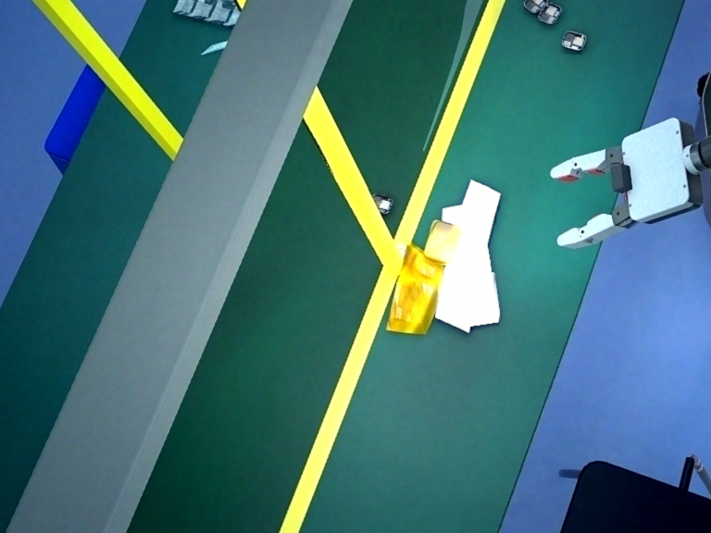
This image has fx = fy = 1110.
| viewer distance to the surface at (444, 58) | 2.27 metres |
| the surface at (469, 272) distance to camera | 2.11 metres |
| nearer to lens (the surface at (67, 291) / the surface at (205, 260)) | the surface at (205, 260) |
